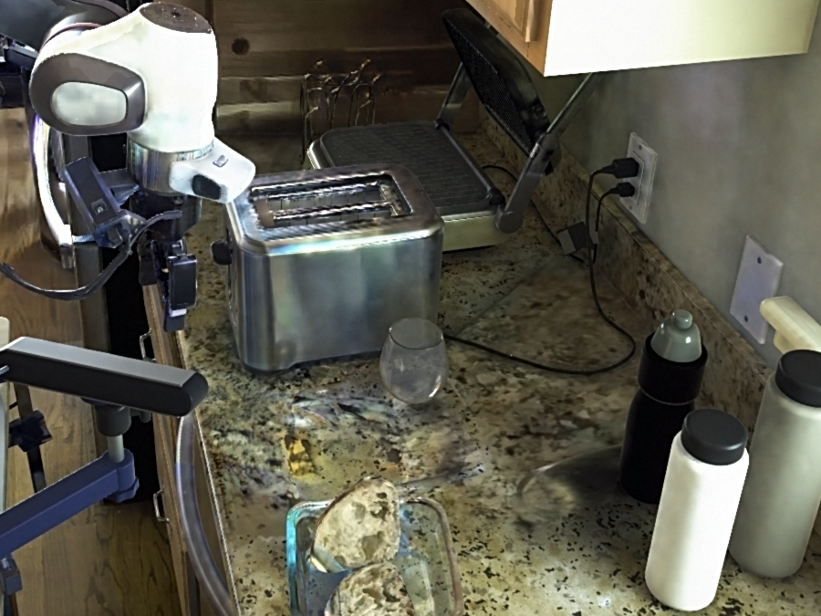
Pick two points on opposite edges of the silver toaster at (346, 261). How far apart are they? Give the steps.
Real size ~ 29.2 cm
Opposite edges: (225, 281), (442, 246)
Apparent size = sqrt((442 - 225)**2 + (281 - 246)**2) = 220 px
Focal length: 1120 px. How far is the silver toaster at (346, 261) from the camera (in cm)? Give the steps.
Depth = focal length * real size / apparent size = 1120 * 29.2 / 220 = 148.7 cm
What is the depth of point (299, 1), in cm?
194.9
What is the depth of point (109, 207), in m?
1.088
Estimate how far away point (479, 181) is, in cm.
171.6
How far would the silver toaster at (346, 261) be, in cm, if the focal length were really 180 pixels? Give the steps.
Depth = focal length * real size / apparent size = 180 * 29.2 / 220 = 23.9 cm
